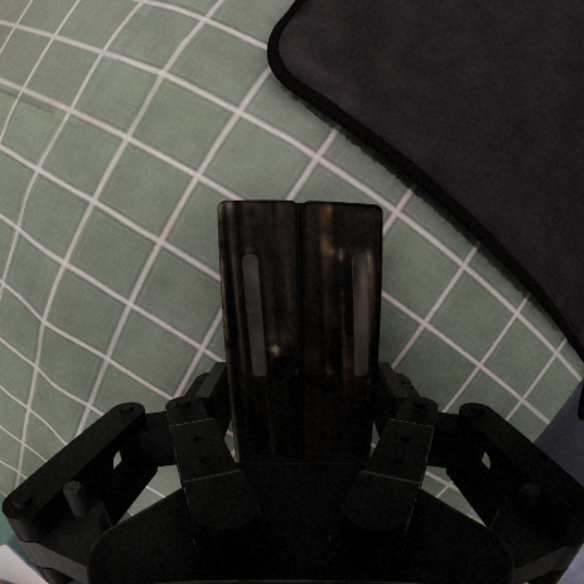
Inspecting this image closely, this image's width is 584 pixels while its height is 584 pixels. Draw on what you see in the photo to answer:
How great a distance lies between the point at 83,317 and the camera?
0.601 ft

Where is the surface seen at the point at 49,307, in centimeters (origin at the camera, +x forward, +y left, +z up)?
(17.9, 14.3, -0.4)

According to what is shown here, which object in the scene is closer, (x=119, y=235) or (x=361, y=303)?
(x=361, y=303)

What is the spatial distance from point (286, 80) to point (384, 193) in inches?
2.94

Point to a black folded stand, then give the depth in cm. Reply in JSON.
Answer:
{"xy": [294, 368], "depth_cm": 13.3}

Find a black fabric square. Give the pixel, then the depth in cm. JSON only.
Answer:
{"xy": [500, 111], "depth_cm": 15.3}

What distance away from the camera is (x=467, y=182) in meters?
0.16

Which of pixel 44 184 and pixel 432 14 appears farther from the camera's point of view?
pixel 44 184

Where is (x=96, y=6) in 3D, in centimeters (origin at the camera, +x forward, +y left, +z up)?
(15.0, 11.7, 18.1)

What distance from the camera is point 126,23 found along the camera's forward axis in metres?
0.15

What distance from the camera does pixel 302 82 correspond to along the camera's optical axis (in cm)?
15.7

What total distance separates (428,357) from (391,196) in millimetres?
91

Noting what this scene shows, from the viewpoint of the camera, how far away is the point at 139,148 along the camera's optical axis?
16.9 centimetres

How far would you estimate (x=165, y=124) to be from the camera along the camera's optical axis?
0.546ft

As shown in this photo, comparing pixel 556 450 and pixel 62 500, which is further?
pixel 556 450

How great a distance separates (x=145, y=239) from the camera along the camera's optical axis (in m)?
0.18

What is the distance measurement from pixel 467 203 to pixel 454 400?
115 mm

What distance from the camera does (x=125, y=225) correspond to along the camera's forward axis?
177 mm

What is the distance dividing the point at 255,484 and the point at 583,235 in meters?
0.22
